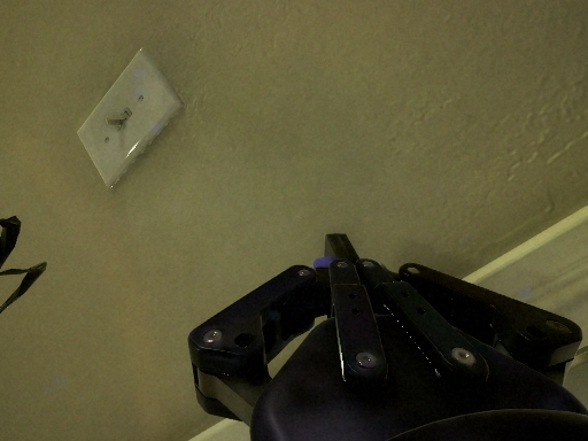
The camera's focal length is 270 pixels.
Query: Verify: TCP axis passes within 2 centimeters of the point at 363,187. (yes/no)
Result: no
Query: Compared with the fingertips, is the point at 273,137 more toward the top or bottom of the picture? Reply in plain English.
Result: The point at 273,137 is closer to the top edge than the fingertips.
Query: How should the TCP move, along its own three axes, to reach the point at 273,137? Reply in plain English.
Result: Shift 3.8 centimeters left, 6.3 centimeters up and 8.5 centimeters forward.
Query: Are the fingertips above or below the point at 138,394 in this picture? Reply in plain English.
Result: In the picture, the fingertips are above the point at 138,394.
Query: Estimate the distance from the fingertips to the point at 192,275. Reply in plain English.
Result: Roughly 15.2 centimeters.
